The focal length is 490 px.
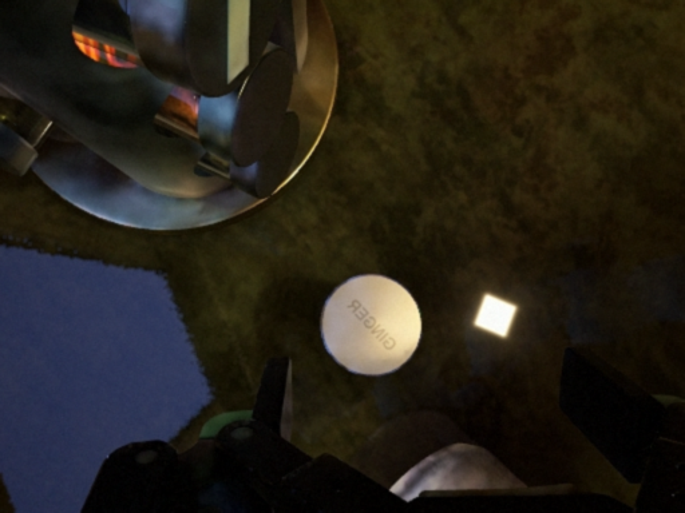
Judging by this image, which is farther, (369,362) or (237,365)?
(237,365)

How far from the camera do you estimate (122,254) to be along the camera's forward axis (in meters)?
0.293

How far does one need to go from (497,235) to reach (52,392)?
0.280 m

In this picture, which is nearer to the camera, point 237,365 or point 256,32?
point 256,32

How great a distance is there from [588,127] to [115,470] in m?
0.327

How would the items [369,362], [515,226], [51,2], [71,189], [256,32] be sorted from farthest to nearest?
[515,226], [71,189], [369,362], [256,32], [51,2]

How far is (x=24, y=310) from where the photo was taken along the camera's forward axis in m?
0.287

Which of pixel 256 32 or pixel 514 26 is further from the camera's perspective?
pixel 514 26

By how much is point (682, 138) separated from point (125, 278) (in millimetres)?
365

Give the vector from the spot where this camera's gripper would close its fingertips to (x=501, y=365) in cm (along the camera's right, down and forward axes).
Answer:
(7.2, 3.1, 13.4)

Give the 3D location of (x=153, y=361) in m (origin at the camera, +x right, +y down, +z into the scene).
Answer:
(-0.111, 0.062, 0.288)

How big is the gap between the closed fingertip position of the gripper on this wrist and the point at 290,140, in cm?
12.6

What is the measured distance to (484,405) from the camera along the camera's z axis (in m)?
0.297

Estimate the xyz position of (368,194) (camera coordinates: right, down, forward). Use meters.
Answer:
(0.016, -0.039, 0.306)

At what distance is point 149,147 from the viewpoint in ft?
0.626

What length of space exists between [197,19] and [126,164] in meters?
0.125

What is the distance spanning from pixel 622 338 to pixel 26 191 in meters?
0.375

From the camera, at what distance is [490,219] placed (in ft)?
1.012

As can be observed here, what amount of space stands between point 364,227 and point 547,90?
0.151 meters

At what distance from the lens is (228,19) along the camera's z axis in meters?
0.117

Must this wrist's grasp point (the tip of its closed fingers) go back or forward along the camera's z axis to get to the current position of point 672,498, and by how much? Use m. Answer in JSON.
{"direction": "back", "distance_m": 0.087}

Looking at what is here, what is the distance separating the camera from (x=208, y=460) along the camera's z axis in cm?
10.5

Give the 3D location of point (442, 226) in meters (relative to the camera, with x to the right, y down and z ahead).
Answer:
(0.062, -0.019, 0.306)

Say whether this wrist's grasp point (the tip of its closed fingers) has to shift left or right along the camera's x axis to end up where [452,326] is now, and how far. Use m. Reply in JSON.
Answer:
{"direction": "right", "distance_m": 0.042}

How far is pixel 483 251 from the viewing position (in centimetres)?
30.6

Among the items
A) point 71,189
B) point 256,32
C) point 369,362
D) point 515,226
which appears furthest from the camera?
point 515,226

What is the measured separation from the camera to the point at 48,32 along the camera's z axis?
0.113m
